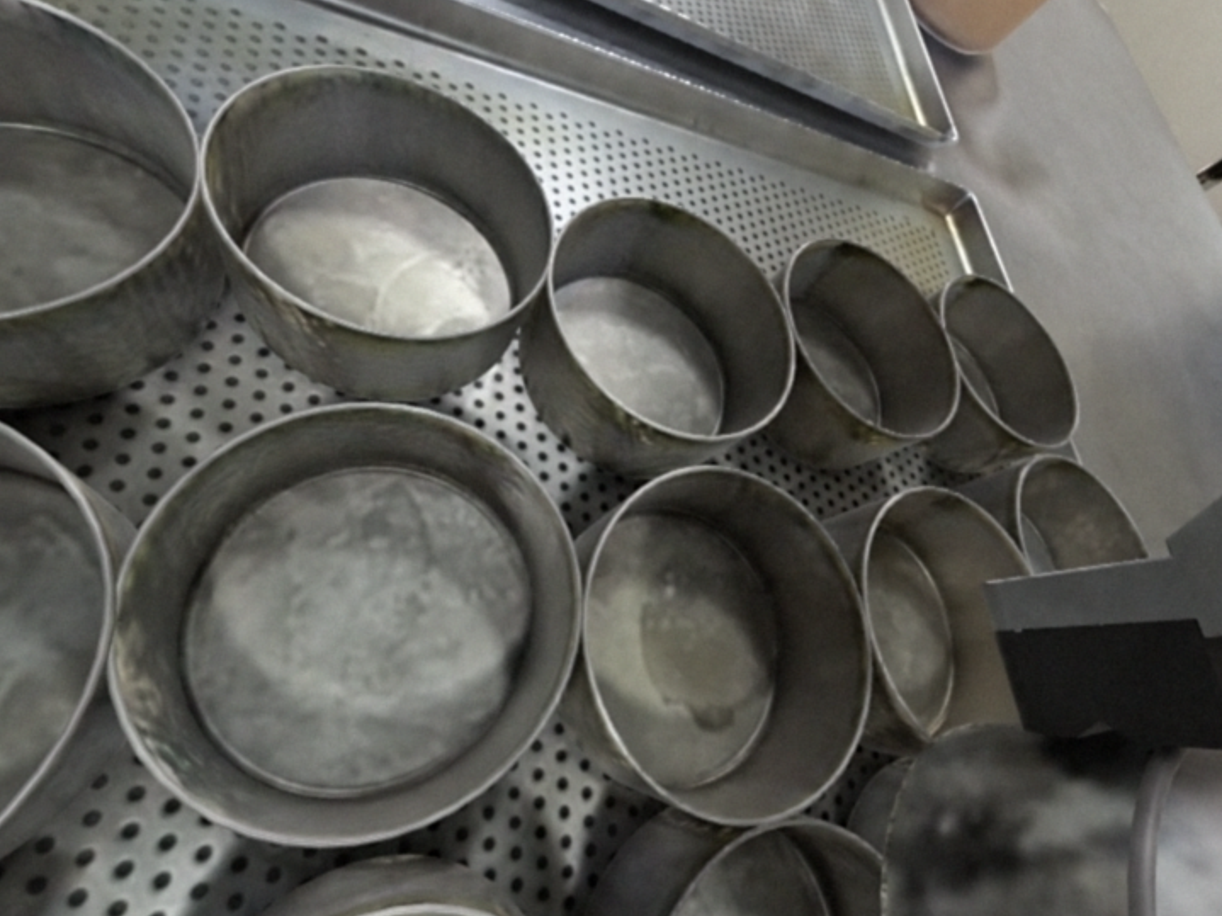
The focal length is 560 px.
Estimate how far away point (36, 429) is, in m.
0.10
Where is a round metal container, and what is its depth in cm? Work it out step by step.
Pixel: (306, 199)
Edges: (287, 365), (437, 90)
Size in the image = √((437 - 287)² + (365 - 90)²) = 313 px
Physical size ≈ 7.0 cm
Depth = focal length · physical size / size in the image = 560 · 7.0 / 313 = 12.5 cm
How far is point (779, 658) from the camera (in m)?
0.14
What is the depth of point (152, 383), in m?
0.11
